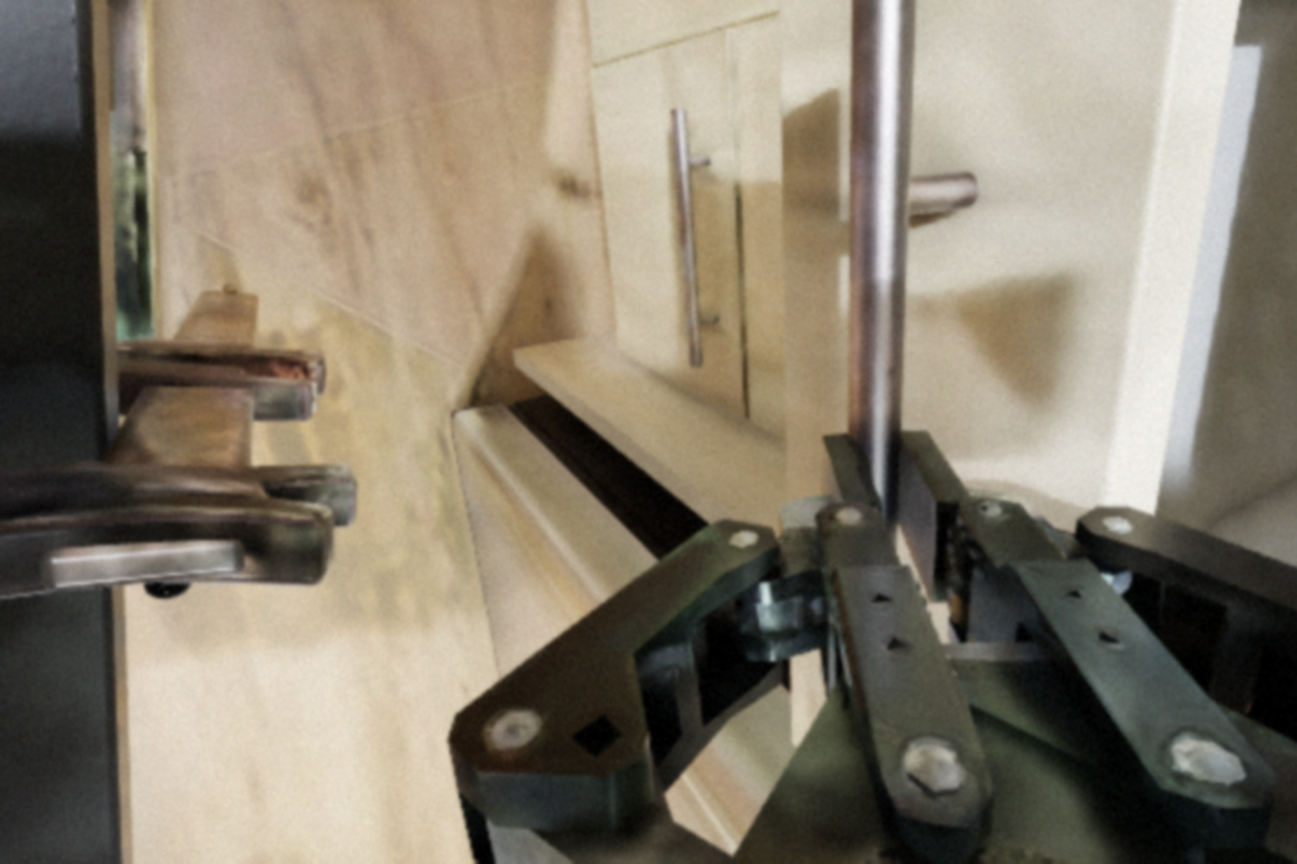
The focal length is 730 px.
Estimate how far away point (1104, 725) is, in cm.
7.8
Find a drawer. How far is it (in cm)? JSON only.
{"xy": [681, 131], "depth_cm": 55.8}
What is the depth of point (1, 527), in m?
0.079
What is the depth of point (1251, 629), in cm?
10.3
